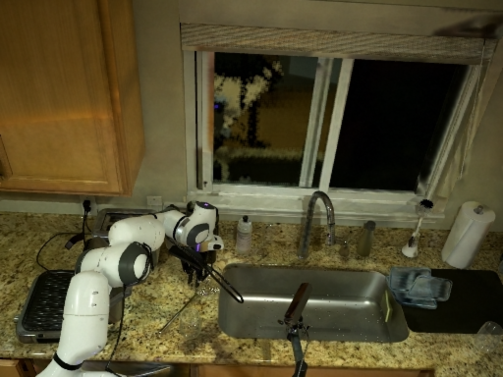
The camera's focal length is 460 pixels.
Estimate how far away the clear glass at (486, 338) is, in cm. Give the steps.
Real span ≈ 12.1 cm
Endpoints: (479, 350), (497, 324)
Span in the image = √((497 − 479)² + (350 − 324)²) = 32 px
Distance = focal length × real span ÷ span in the image = 460 × 12.1 ÷ 32 = 173.9 cm
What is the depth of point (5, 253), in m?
2.01
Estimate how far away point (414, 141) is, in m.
2.02
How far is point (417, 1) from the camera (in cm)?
153.0
